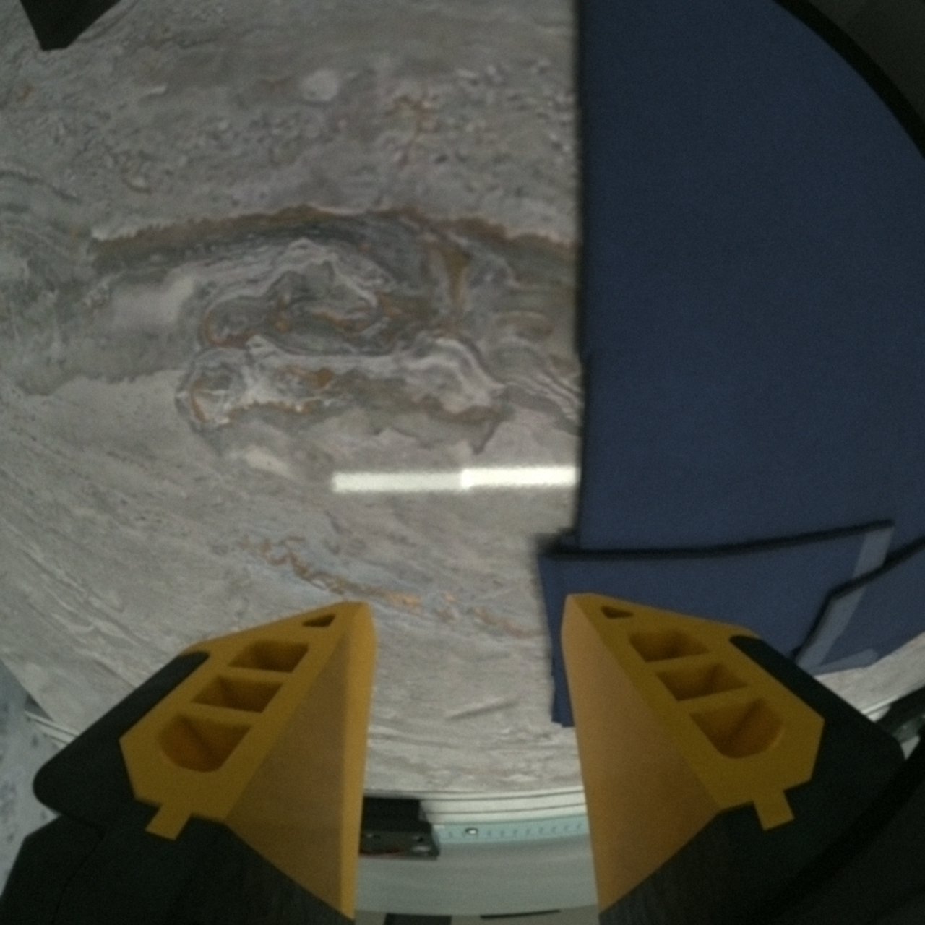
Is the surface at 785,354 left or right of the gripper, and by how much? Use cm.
10 cm right
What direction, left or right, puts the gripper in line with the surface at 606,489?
Right
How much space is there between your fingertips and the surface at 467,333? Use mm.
Roughly 75 mm
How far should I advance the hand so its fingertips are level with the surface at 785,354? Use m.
Roughly 0.05 m
